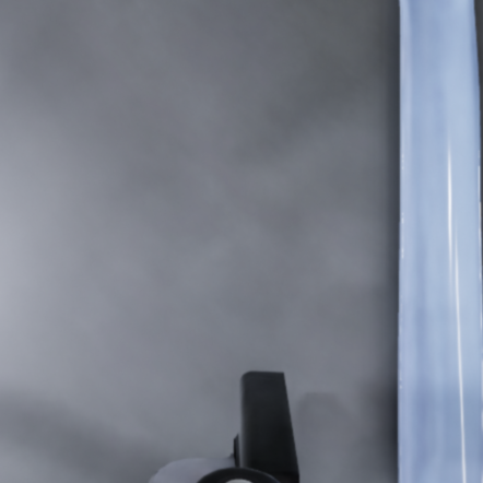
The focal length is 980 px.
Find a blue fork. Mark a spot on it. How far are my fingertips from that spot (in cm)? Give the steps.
Where the fingertips would meet: pixel (408, 426), depth ≈ 16.3 cm
Blue fork: pixel (447, 250), depth ≈ 19.2 cm
Forward = object depth − fingertip depth = 19.2 − 16.3 = 2.9 cm
Right of the fingertips ≈ 1.4 cm
Down from the fingertips ≈ -2.9 cm
Total distance = √(forward² + right² + down²) = √(2.9² + 1.4² + (-2.9)²) = 4.3 cm
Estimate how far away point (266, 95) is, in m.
0.202
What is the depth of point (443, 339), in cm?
19.1
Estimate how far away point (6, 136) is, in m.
0.202
